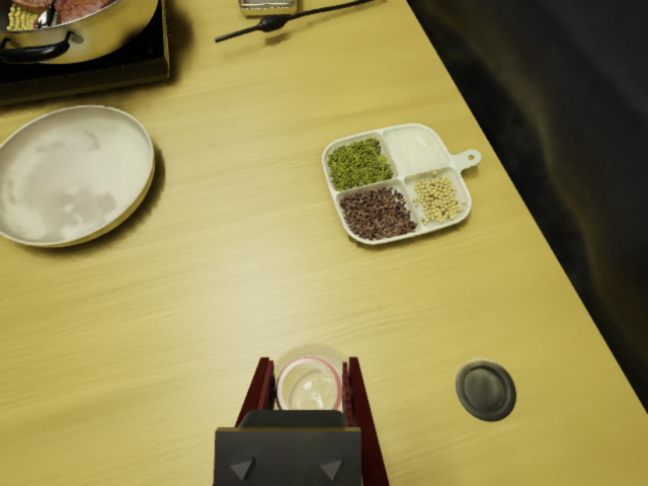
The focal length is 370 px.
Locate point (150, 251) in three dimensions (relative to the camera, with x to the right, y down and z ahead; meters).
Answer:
(-0.211, 0.010, 0.450)

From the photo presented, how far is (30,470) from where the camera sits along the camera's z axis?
1.165 feet

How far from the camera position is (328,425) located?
75 mm

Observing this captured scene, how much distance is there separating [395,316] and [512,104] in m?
0.383

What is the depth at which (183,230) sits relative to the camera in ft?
1.516

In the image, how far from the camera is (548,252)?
44.6cm

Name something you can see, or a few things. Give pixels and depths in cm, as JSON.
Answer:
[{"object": "silver steel pot", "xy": [67, 37], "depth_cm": 43.1}, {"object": "white plate", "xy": [42, 182], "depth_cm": 48.9}, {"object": "black power cord", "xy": [269, 26], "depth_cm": 57.4}]

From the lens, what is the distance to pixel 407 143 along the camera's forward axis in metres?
0.513

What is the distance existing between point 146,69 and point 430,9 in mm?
472

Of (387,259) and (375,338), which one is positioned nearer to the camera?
(375,338)

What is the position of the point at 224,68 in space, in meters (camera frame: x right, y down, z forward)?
(-0.157, -0.274, 0.582)

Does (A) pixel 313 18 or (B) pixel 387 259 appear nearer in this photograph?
(B) pixel 387 259

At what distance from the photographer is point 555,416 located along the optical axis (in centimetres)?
37.1

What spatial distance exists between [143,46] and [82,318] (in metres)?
0.383

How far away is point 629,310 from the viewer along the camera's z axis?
0.378 m

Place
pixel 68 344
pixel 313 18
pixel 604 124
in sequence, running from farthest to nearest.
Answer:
pixel 313 18
pixel 68 344
pixel 604 124

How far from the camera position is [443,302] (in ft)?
1.382

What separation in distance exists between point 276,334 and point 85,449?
0.696ft
